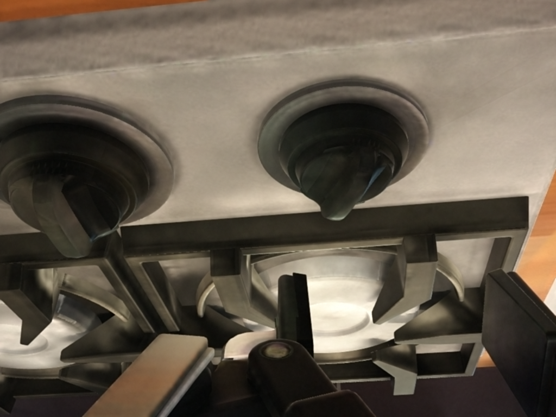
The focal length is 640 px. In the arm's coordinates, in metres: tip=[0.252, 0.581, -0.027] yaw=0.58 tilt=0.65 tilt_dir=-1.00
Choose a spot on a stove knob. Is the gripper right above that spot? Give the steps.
Stove knob: at (340, 150)
Going straight down, the gripper lands at: (379, 188)
Error right in the picture ≈ -0.014 m
Error up in the picture ≈ 0.025 m
Picture right, in the arm's axes = (cos(yaw), sin(yaw)) = (cos(0.58), sin(0.58)) = (0.836, 0.548)
Picture up, in the arm's axes = (-sin(yaw), cos(yaw)) = (-0.548, 0.836)
Move = error right × picture right + error up × picture up = -0.014 × (0.836, 0.548) + 0.025 × (-0.548, 0.836) = (-0.025, 0.013) m
New position = tip + move = (0.252, 0.581) + (-0.025, 0.013) = (0.227, 0.594) m
Length of the move = √((-0.025)² + 0.013²) = 0.028 m
Lined up (within 0.02 m)? 0.028 ≥ 0.02, so no
